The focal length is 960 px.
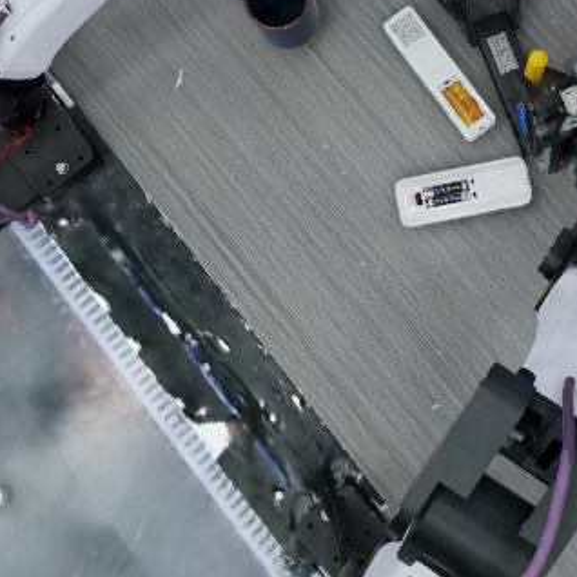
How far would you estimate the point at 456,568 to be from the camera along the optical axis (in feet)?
1.874

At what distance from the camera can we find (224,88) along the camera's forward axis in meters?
1.007

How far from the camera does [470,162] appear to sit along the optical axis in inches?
37.70

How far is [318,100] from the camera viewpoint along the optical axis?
989 millimetres

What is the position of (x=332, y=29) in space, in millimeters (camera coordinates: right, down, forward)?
(46, -269, 990)

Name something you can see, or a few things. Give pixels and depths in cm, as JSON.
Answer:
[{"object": "white remote control", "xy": [508, 189], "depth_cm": 92.8}, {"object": "dark blue mug", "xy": [280, 13], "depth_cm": 99.5}]

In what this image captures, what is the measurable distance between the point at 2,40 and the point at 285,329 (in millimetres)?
374

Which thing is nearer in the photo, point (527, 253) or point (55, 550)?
point (527, 253)

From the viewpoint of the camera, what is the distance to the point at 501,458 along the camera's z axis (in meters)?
0.937

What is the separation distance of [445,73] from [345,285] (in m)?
0.236

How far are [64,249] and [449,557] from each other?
59.2 centimetres

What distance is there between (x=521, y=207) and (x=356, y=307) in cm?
19.4

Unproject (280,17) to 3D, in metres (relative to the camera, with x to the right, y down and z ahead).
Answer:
(-0.009, -0.282, 0.995)

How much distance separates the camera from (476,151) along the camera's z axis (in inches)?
37.68

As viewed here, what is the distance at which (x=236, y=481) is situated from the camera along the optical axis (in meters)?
0.979

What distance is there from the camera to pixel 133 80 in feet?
3.360
